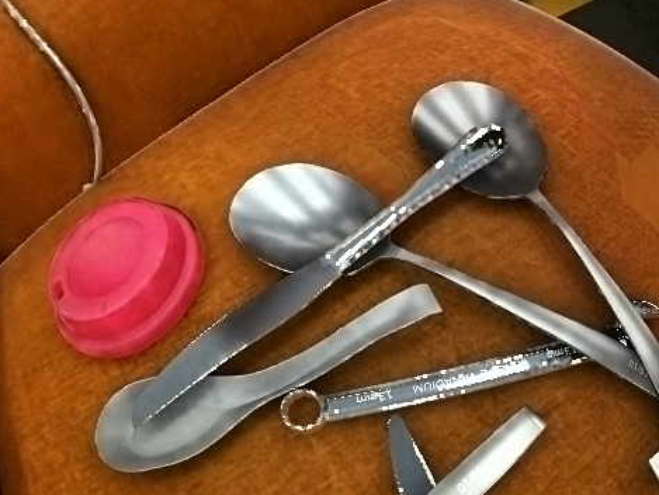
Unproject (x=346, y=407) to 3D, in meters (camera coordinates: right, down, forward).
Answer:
(0.008, 0.063, 0.191)

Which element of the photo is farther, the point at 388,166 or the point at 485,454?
the point at 388,166

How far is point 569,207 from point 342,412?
0.486 feet

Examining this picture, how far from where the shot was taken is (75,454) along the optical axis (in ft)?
0.68

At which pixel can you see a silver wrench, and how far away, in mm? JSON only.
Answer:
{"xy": [493, 374], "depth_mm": 186}

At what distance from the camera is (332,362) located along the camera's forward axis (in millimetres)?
194

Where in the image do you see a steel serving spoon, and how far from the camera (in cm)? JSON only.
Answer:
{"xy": [454, 101], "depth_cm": 26.4}

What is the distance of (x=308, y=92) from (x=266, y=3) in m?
0.10

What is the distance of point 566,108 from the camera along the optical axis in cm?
26.3

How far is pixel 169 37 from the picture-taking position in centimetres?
31.9

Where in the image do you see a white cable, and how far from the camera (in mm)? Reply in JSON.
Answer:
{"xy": [70, 83], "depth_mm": 282}

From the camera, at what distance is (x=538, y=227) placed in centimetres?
22.6

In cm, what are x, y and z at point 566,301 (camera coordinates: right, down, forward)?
(10.6, 2.2, 20.3)

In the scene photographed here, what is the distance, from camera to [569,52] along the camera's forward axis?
0.978ft

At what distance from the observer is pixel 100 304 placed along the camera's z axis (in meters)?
0.22

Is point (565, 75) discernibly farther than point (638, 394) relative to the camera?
Yes

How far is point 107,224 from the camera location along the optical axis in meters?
0.26

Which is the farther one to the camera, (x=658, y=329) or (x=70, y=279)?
(x=70, y=279)

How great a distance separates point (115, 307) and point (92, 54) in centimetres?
19.0

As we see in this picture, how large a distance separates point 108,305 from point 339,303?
0.11m

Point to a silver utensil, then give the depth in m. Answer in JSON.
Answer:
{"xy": [468, 485], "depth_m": 0.145}
